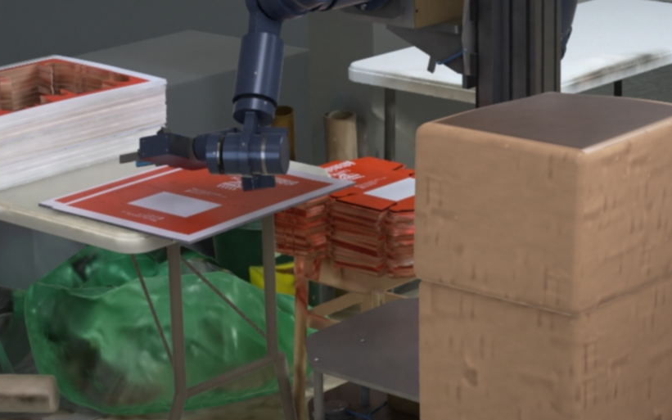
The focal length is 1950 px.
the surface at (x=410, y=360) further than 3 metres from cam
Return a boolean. True
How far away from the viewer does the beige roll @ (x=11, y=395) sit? About 4.7 metres.
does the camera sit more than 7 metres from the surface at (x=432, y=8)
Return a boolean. False
